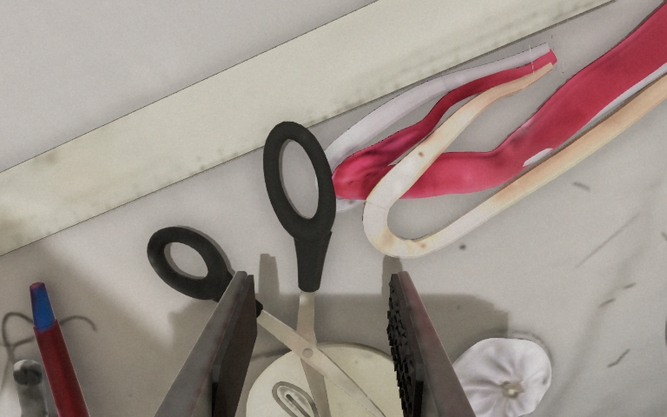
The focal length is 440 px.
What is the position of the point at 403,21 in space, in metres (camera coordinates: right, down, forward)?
(0.026, -0.069, 0.164)

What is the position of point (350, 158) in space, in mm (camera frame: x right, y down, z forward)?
(7, -20, 175)

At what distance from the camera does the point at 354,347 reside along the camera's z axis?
0.21m

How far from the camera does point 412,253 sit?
19.2cm

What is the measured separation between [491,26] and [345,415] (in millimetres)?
191

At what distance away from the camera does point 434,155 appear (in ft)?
0.56

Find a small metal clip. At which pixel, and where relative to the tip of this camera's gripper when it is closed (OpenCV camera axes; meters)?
[289, 385], offset (-0.018, 0.053, 0.058)

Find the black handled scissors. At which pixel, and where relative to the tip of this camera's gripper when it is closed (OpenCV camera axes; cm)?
(305,238), offset (-0.8, -2.2, 2.3)

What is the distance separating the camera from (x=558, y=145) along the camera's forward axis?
179mm

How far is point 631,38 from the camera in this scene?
6.50 inches

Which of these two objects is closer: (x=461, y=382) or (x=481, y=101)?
(x=481, y=101)

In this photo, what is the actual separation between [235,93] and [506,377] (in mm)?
177

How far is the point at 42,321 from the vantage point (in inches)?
7.90

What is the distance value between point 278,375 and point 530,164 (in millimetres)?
152

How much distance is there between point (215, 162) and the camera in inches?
7.17

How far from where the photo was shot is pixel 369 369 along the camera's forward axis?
217mm

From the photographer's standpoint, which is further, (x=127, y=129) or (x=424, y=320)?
(x=127, y=129)

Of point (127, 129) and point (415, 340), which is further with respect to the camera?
point (127, 129)

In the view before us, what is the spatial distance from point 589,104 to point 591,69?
13 millimetres
